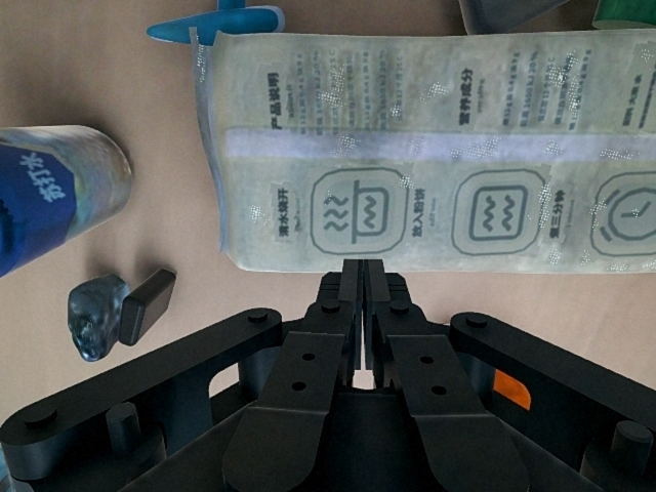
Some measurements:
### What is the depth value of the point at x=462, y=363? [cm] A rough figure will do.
approx. 10 centimetres

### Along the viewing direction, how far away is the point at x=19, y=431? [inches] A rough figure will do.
approx. 3 inches

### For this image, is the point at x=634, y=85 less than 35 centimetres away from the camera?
yes

